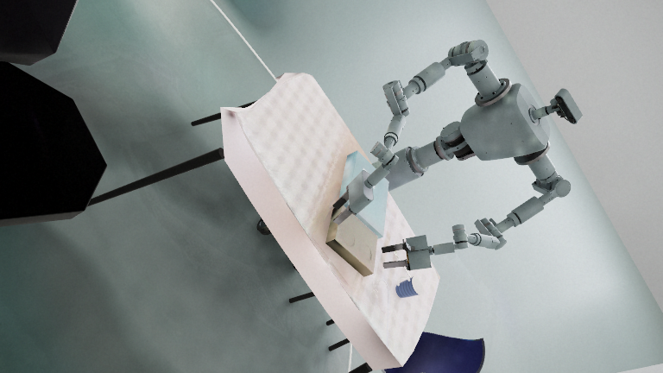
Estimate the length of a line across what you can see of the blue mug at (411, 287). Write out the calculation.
Real size ≈ 11.3 cm
Opposite edges: (395, 287), (422, 287)
Apparent size = 422 - 395 = 27 px
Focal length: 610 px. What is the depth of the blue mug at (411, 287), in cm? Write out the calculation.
Distance from the camera = focal length · real size / apparent size = 610 · 11.3 / 27 = 255.3 cm
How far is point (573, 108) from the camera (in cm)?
246.9
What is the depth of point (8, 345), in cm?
204.2
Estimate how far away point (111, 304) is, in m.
2.397
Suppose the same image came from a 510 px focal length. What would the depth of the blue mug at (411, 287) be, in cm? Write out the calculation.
Distance from the camera = focal length · real size / apparent size = 510 · 11.3 / 27 = 213.4 cm
